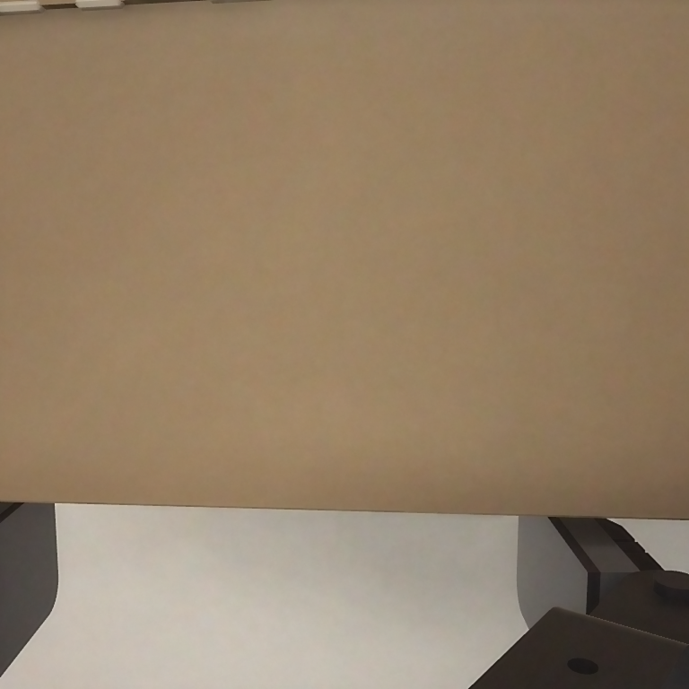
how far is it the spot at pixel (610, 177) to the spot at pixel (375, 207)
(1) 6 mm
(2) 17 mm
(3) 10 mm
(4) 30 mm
4

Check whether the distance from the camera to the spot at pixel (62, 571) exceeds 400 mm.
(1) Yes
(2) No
2

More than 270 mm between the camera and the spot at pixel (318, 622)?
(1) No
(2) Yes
1

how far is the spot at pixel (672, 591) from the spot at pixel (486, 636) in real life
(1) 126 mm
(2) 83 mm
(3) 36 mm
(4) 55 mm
1

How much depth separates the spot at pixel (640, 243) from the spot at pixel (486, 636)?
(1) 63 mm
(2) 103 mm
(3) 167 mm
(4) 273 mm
2

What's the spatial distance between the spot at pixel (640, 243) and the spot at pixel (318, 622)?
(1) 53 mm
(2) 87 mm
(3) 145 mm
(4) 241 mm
3

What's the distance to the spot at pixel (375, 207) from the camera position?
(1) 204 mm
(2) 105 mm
2

